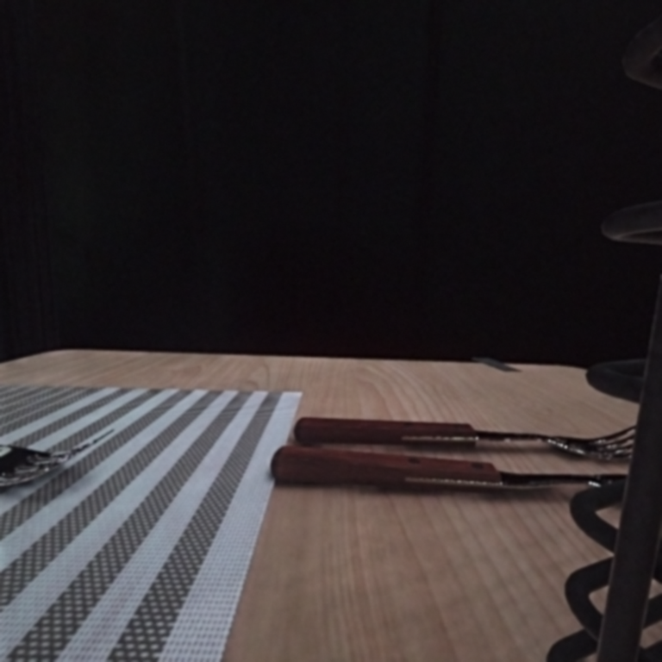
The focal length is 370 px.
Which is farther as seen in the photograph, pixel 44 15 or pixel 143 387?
pixel 44 15

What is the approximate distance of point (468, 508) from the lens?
5.76 inches

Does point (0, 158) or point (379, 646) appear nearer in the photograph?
point (379, 646)

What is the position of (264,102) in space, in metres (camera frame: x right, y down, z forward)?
(-0.207, -0.709, 1.136)

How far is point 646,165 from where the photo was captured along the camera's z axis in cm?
103.4

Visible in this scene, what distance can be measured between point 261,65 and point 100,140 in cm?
58.5

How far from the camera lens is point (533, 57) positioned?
3.436 feet

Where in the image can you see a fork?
(9, 454)

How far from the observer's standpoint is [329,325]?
1.231 m

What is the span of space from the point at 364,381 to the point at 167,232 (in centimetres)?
117.9

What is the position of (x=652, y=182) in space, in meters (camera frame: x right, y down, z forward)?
(0.918, -0.424, 1.045)

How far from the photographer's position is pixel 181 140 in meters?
1.211

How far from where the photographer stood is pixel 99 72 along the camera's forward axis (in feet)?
3.882

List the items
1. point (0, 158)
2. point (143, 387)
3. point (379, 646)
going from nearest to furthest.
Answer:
1. point (379, 646)
2. point (143, 387)
3. point (0, 158)

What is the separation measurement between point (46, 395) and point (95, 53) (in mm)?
1423

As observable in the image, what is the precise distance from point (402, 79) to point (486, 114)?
275 millimetres

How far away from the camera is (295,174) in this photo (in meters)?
1.161

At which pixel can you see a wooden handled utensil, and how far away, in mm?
[375, 475], 155 mm

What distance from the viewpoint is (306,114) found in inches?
44.82
